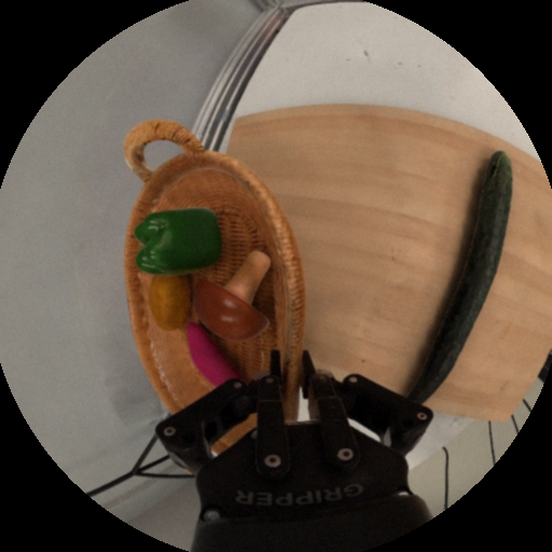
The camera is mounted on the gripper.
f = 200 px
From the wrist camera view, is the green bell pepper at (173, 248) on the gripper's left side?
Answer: yep
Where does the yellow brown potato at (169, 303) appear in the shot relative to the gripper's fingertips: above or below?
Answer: above
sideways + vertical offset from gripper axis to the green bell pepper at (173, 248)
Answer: 9.8 cm left, 9.1 cm up
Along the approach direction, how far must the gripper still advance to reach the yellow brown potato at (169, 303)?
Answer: about 6.8 cm
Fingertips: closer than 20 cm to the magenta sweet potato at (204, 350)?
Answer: yep
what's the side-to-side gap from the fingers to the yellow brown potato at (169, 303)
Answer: 13.9 cm left
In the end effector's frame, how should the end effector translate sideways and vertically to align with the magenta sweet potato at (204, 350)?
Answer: 9.5 cm left, 2.6 cm down
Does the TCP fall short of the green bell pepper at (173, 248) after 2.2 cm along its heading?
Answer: nope
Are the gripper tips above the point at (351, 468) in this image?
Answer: yep
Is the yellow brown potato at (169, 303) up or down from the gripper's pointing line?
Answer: up
